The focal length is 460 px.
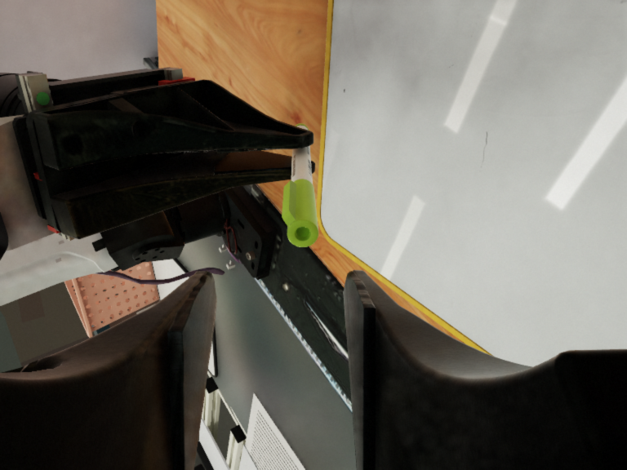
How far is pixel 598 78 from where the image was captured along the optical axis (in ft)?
0.722

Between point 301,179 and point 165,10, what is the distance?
533mm

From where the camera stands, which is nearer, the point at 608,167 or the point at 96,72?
the point at 608,167

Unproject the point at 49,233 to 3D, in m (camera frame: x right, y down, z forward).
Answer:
(-0.135, -0.001, 0.237)

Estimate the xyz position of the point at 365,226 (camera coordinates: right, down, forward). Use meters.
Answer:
(0.044, -0.007, 0.395)

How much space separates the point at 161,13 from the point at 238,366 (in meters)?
0.551

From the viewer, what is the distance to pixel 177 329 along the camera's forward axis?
9.5cm

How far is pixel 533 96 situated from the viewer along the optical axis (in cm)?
24.7

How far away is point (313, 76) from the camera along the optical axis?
15.80 inches

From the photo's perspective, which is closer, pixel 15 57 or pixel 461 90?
pixel 461 90

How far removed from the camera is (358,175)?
383 mm

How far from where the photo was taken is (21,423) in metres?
0.048

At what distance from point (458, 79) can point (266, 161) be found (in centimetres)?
12.9

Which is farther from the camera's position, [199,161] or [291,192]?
[199,161]

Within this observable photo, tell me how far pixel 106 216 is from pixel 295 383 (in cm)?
44.9

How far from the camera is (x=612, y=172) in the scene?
0.744 ft

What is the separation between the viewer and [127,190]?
0.744ft
